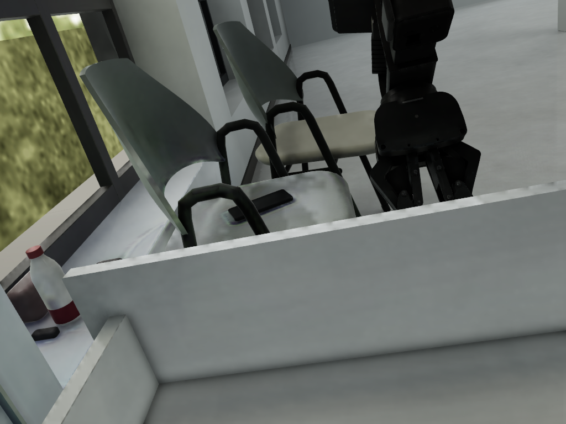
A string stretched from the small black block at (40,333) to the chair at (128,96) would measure 22 in.
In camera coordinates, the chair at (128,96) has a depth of 42 in.
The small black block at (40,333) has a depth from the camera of 37 in.
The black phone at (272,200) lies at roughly 45 in from the camera.
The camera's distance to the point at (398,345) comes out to 15 in.
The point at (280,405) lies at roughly 14 in from the camera.
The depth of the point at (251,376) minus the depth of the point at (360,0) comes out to -3 in.
